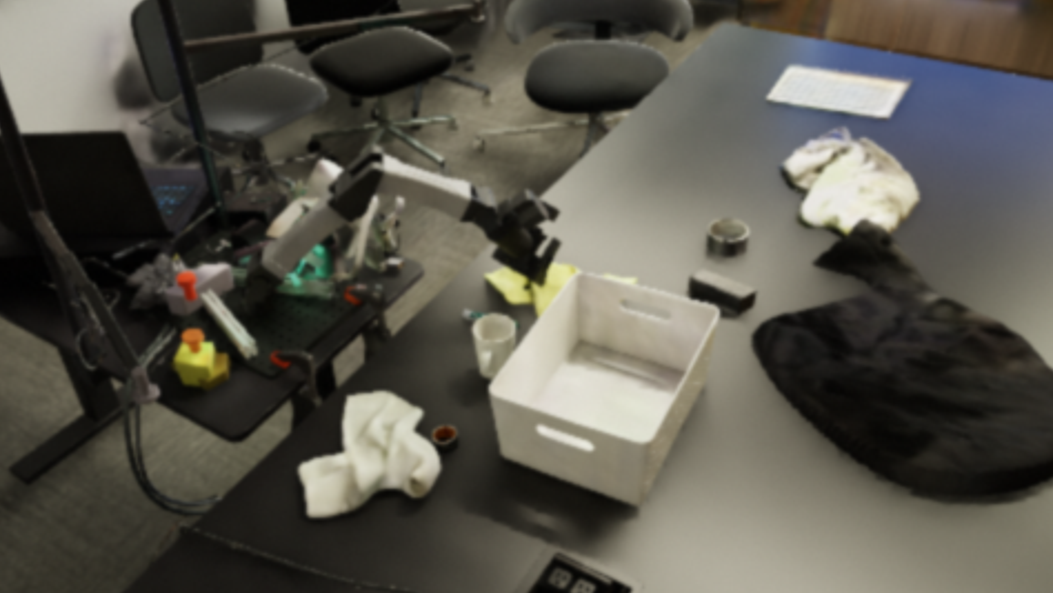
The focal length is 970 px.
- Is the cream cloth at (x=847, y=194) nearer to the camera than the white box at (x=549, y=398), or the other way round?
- When the white box at (x=549, y=398) and the cream cloth at (x=847, y=194) are compared by distance to the camera, the closer is the white box.
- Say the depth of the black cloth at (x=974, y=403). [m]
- Seen from the camera, the black cloth at (x=974, y=403) lies at a depth of 1.69 m.
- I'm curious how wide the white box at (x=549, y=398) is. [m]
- In reality, the white box at (x=549, y=398) is 0.32 m wide.
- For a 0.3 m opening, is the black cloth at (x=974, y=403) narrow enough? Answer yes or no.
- no
